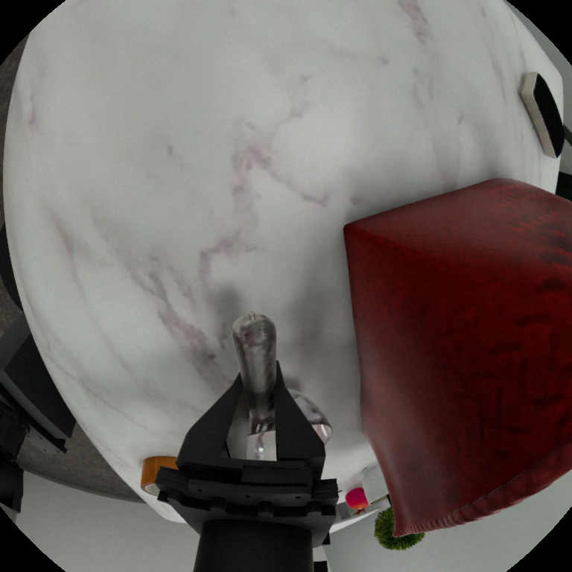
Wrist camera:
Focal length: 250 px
Input: Could you estimate how far the red pomegranate @ <354, 500> is from the camera? In centimetres, please.
Output: 48.4 cm
Input: I'd like the distance from the camera to pixel <468, 304>. In centimetres, please.
Output: 7.6 cm
Input: Which is closer: pixel <278, 523>, pixel <181, 252>?
Output: Pixel <278, 523>
Input: Range to pixel <375, 21>? In centimetres, please.
Output: 9.2 cm
Input: Would you say pixel <425, 147> or pixel <78, 415> is farther from the camera?
Output: Pixel <78, 415>
Input: Let me know the depth of pixel <315, 196>. In centimetres, please.
Output: 14.7 cm
